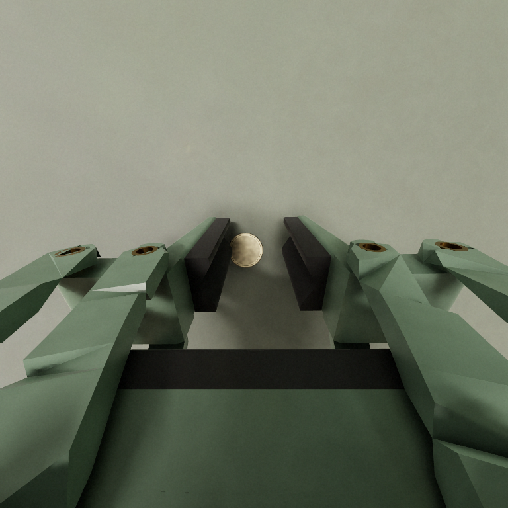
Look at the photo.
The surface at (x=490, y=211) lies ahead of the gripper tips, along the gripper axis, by 18 millimeters.
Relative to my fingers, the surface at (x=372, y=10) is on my right.
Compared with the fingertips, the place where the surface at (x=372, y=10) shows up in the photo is higher.
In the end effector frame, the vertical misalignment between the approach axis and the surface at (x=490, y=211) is 10 millimeters up.
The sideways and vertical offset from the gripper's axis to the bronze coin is 5 millimeters to the left and 17 millimeters down.
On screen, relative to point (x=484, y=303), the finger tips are higher.
